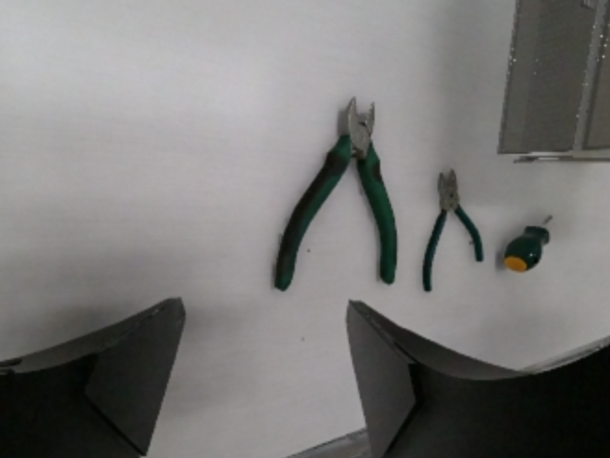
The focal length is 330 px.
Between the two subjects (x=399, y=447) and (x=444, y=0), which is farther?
(x=444, y=0)

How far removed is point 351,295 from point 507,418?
26.4cm

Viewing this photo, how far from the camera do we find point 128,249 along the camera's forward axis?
0.203 metres

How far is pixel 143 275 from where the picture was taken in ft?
0.689

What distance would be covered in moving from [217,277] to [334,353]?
141 mm

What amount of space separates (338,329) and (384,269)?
2.72 inches

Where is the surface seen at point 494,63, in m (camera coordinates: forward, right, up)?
(0.366, 0.187, 0.165)

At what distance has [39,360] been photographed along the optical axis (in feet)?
0.218

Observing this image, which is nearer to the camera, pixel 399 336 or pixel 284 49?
pixel 399 336

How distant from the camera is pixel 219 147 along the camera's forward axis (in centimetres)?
22.6

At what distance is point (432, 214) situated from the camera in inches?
13.88

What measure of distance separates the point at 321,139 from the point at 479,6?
0.216m

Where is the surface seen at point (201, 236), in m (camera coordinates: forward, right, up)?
(0.227, -0.074, -0.006)

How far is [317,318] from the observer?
0.294 m

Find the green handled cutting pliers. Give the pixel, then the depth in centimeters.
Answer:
(356,143), 27.1 centimeters

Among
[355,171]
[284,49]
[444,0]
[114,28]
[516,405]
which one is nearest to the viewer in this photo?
[516,405]

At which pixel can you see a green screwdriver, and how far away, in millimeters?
(534, 240), 411 millimeters

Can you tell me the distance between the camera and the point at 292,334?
0.281 metres

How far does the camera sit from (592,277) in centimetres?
57.9
